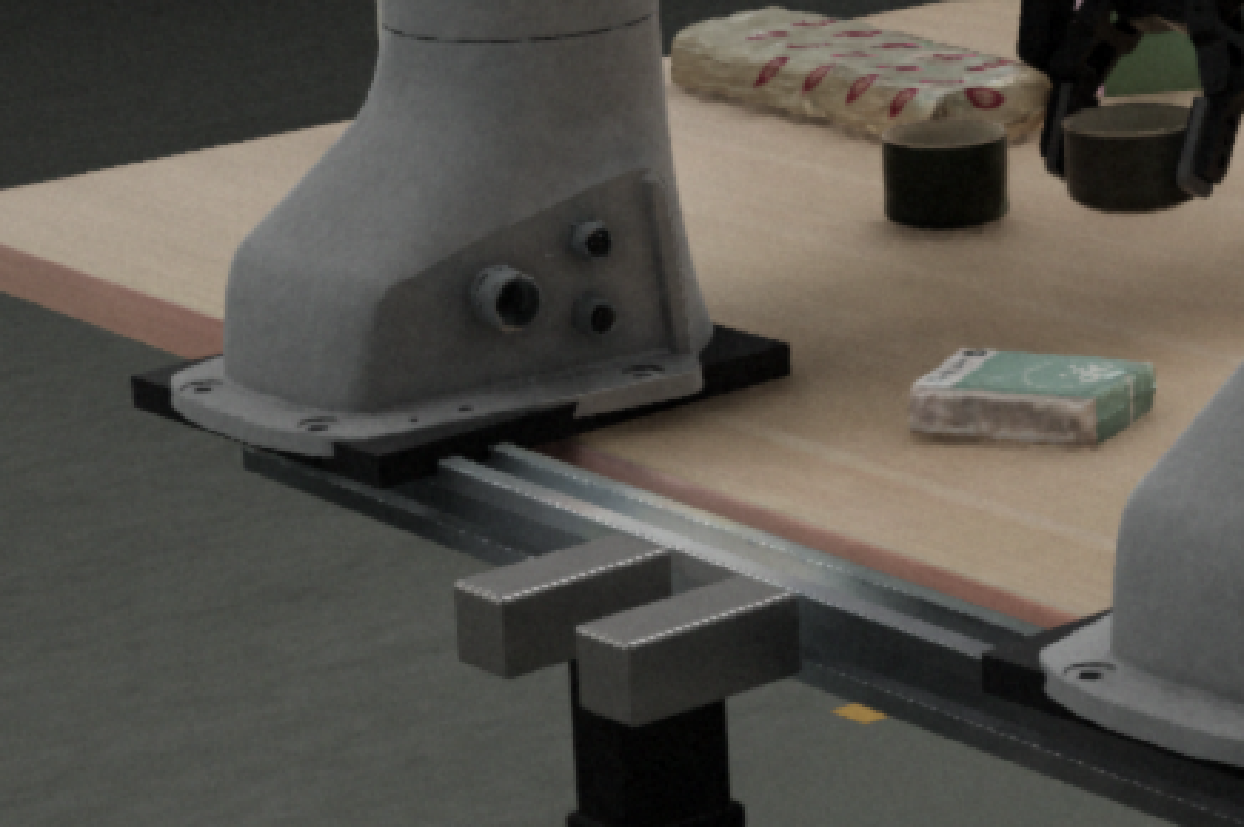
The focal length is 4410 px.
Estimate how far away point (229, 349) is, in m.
1.74
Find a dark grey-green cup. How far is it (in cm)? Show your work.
Location: (1119, 152)
Opposite edges: (1064, 158), (1177, 158)
Span in pixels = 1177 − 1064 = 113 px
Actual span ≈ 4.8 cm
Distance = focal length × actual span ÷ span in pixels = 4410 × 4.8 ÷ 113 = 187.3 cm
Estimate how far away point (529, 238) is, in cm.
170.4
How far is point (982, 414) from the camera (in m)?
1.68
